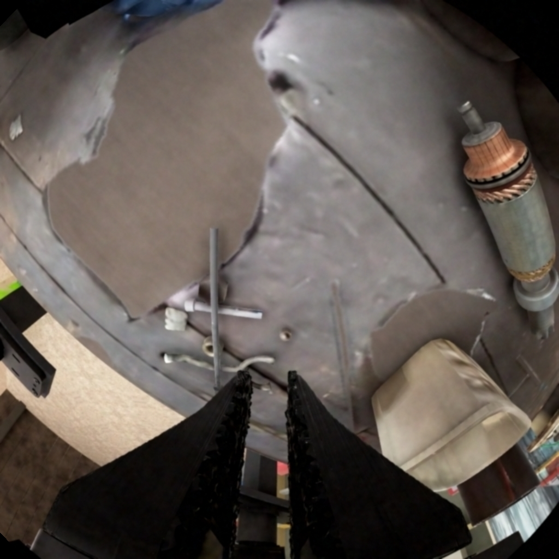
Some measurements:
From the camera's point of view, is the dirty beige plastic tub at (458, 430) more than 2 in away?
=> yes
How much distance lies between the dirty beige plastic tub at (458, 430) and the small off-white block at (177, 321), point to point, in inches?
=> 7.4 in
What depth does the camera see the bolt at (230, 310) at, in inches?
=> 6.2 in
